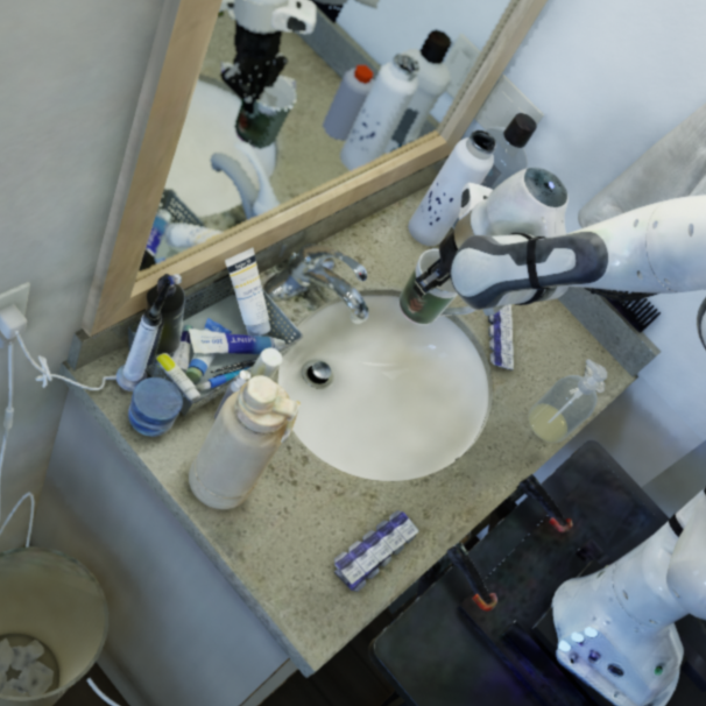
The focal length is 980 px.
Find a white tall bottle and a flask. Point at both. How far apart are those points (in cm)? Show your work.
White tall bottle: at (437, 223), depth ≈ 178.1 cm
Flask: at (230, 481), depth ≈ 131.1 cm
Gap across the image ≈ 50.6 cm
Depth gap = 178.1 − 131.1 = 47.0 cm
Distance = √(gap across the image² + depth gap²) = √(50.6² + 47.0²) = 69.1 cm
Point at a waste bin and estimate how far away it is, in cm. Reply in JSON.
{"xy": [1, 650], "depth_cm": 189.4}
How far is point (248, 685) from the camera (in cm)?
155.2
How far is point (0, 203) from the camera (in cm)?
100.2
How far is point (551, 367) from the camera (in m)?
1.793
